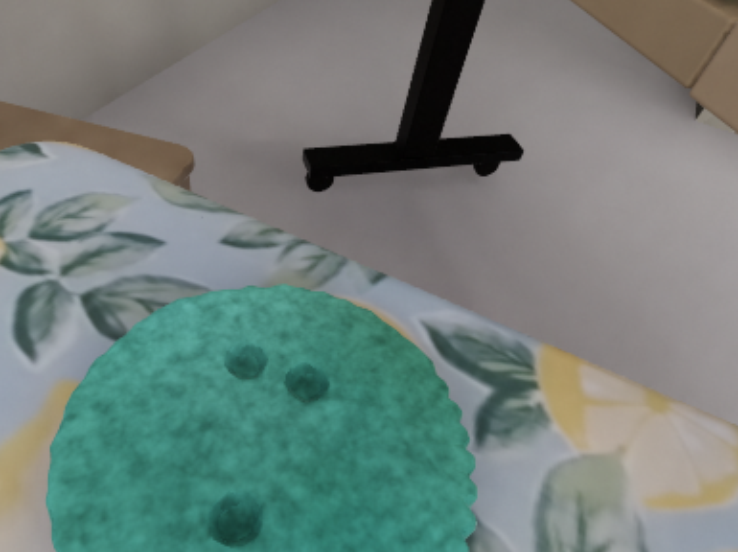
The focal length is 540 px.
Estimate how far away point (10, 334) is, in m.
0.173
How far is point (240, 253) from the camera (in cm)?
21.0
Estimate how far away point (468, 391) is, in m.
0.180
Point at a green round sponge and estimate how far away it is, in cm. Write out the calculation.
Position in the image: (357, 447)
Endpoints: (49, 451), (469, 451)
Size in pixels = 469 - 49 = 420 px
Physical size ≈ 9.6 cm
Depth = focal length · physical size / size in pixels = 540 · 9.6 / 420 = 12.3 cm
